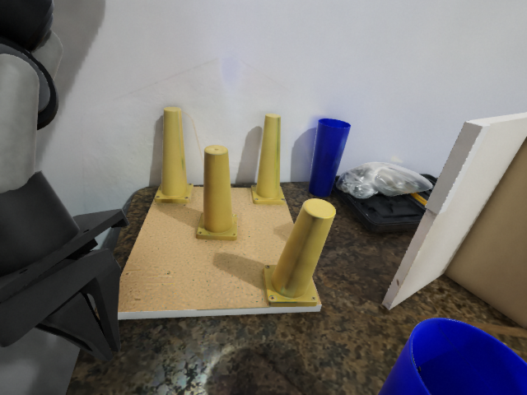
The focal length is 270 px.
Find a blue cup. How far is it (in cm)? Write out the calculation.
Position in the image: (322, 162)
Endpoints: (319, 197), (335, 119)
Apparent size = sqrt((335 - 319)^2 + (197 - 119)^2) = 80 px
Actual size: about 16.4 cm
Depth = focal length * actual size / apparent size = 270 * 16.4 / 80 = 55.4 cm
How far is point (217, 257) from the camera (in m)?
0.388
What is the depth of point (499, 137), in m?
0.265
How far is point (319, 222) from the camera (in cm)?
23.5
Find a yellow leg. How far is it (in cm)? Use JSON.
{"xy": [215, 178], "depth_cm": 34.7}
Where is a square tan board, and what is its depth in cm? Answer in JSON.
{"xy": [262, 251], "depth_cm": 40.8}
